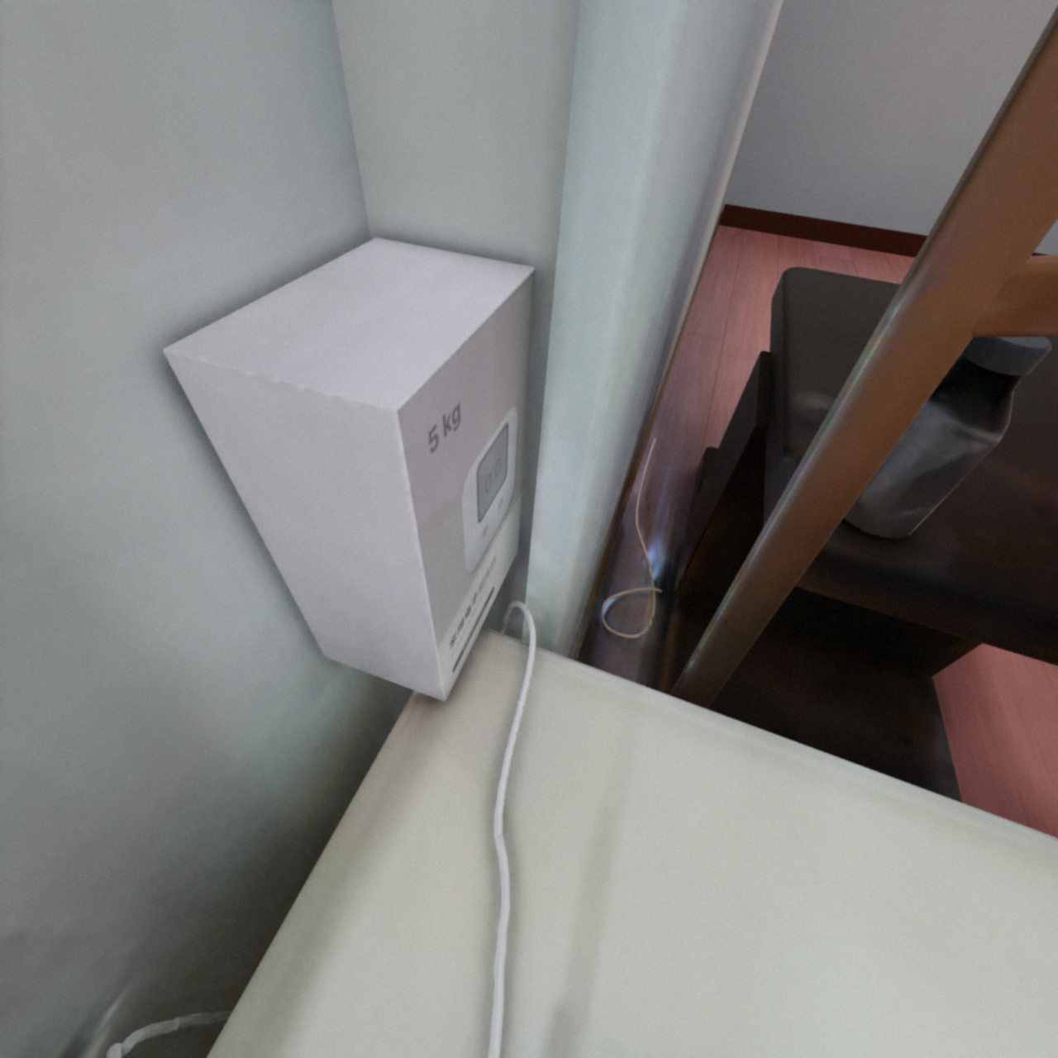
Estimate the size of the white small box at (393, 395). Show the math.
Physical size ≈ 17.5 cm
Opposite edges: (324, 264), (498, 592)
Size in the image = √((498 − 324)² + (592 − 264)²) = 371 px
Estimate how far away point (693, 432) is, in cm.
118.8
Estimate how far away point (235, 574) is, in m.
0.188
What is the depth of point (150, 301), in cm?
13.0
